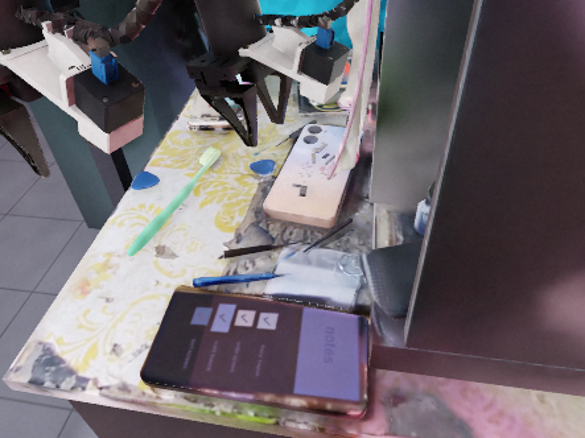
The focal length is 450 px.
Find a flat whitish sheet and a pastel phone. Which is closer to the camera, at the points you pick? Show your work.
Flat whitish sheet: at (324, 286), depth ≈ 38.5 cm
Pastel phone: at (299, 209), depth ≈ 44.4 cm
Depths: 38.5 < 44.4
Answer: flat whitish sheet
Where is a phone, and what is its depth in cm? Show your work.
Location: (254, 364)
Edges: (155, 334), (368, 369)
Span in the image = √((368 − 155)² + (369 − 334)²) = 216 px
Actual span ≈ 16.5 cm
Depth = focal length × actual span ÷ span in the image = 450 × 16.5 ÷ 216 = 34.4 cm
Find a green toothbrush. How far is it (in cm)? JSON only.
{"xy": [156, 222], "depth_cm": 44.2}
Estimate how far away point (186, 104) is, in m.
0.645
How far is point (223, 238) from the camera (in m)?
0.440
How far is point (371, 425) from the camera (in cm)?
30.0
